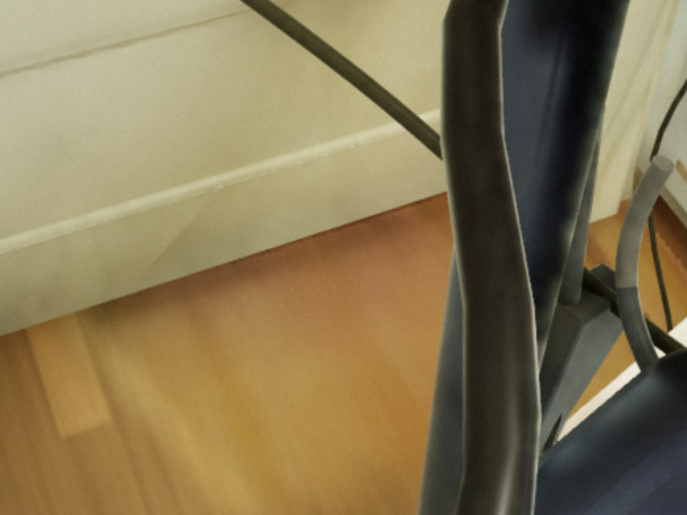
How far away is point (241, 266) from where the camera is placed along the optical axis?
1.668 metres

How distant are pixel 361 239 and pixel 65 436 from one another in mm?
481

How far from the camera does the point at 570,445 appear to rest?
0.285 metres

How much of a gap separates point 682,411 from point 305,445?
121.7cm

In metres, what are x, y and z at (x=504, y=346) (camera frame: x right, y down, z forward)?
(0.021, 0.012, 0.158)

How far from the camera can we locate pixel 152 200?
1.507m

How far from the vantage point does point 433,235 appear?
170.8 cm

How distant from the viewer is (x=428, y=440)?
0.377 meters

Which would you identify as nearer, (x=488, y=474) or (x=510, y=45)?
(x=488, y=474)

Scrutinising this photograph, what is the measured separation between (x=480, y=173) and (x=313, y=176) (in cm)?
141.9

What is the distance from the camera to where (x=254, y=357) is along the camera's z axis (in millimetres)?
1570

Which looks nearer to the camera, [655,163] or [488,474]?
[488,474]

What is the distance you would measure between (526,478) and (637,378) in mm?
158

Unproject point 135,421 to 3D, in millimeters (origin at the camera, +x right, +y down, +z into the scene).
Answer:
(-254, 202, 1507)

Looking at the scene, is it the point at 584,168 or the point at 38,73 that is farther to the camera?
the point at 38,73

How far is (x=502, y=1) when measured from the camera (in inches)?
7.73

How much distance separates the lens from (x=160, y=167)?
1480 millimetres

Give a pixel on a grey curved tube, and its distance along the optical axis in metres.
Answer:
(624, 272), 0.327 metres
